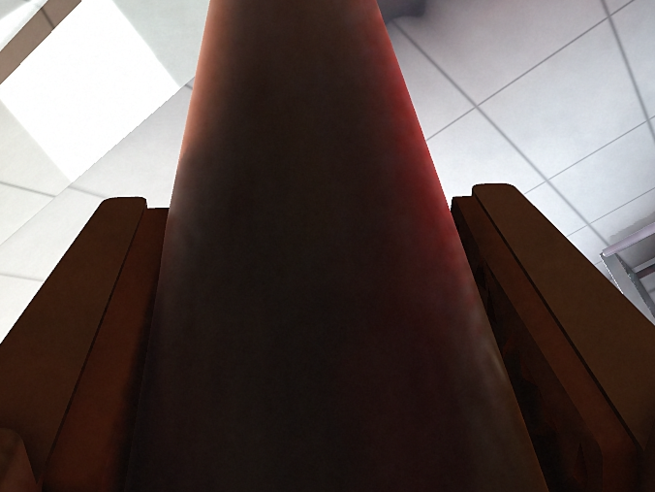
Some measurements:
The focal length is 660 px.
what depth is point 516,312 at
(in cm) 4.9 cm
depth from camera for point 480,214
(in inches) 2.4 in
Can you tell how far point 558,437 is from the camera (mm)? 41 mm
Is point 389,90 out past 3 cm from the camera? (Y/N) Y
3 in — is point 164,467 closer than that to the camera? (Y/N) Y
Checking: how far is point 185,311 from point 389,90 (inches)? 1.3 in
